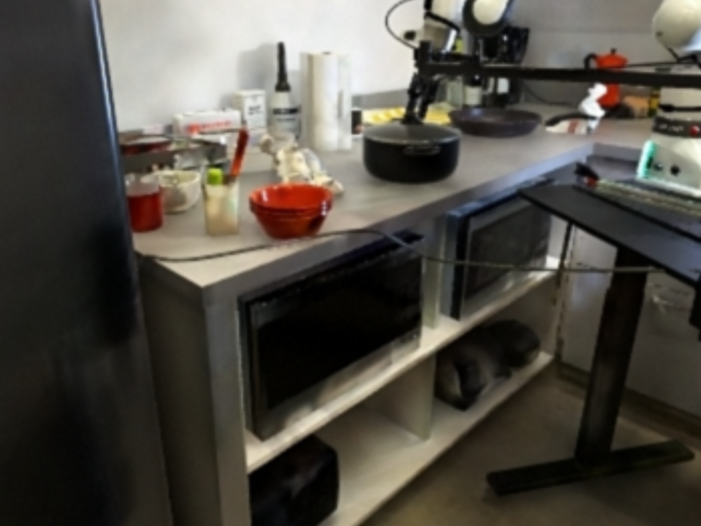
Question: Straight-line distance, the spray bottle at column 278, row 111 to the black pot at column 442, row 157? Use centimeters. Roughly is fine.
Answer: 63

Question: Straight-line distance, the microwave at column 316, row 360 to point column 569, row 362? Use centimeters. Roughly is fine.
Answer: 133

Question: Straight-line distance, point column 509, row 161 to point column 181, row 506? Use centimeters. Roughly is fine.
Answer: 120

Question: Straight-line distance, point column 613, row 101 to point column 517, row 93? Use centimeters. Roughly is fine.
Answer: 46

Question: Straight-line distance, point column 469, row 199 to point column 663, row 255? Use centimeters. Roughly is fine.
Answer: 45

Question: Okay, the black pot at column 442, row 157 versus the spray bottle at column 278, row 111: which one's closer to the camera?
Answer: black pot

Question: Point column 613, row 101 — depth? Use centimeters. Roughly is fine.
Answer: 229

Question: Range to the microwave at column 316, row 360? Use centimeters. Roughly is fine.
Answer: 123

